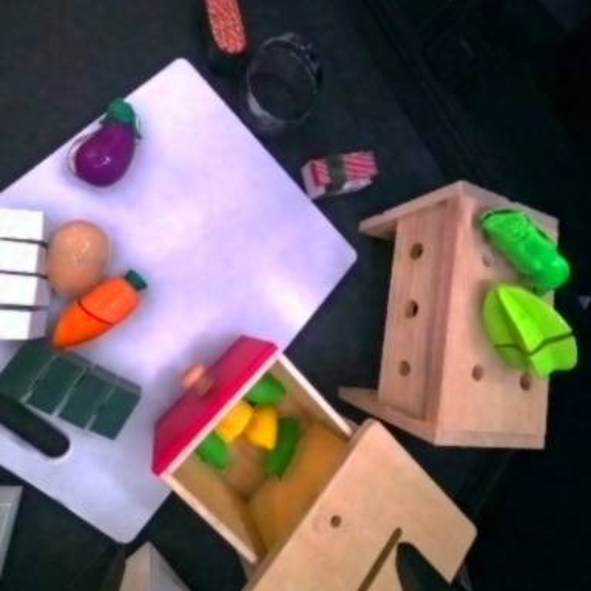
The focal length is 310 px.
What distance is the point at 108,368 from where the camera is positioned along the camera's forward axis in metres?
0.25

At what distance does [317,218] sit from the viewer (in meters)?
0.35

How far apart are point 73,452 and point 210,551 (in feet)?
0.54

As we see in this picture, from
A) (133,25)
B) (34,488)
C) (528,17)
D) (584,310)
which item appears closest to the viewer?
(34,488)

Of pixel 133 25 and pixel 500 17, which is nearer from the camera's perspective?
pixel 133 25

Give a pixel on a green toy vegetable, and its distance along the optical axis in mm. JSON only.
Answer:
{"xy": [519, 244], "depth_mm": 258}

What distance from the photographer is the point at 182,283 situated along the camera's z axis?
0.925 ft

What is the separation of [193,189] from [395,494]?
1.020ft

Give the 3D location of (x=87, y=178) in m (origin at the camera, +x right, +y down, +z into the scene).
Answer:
(-0.167, -0.093, 0.227)

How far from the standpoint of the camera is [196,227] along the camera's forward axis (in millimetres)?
289

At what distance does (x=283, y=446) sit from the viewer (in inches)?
11.71

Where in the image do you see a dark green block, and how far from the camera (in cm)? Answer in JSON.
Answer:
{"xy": [87, 409], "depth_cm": 21.4}

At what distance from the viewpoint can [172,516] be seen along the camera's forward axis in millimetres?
279

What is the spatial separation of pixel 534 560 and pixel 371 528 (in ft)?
0.85

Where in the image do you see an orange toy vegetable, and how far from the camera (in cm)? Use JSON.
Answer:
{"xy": [119, 303], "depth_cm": 23.0}

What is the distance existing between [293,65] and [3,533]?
1.573 ft

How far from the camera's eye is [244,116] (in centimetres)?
32.0

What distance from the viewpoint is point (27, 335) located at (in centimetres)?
19.7

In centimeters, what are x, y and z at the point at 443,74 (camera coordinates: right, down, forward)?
(18.0, -27.8, 41.4)

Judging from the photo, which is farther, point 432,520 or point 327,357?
point 327,357
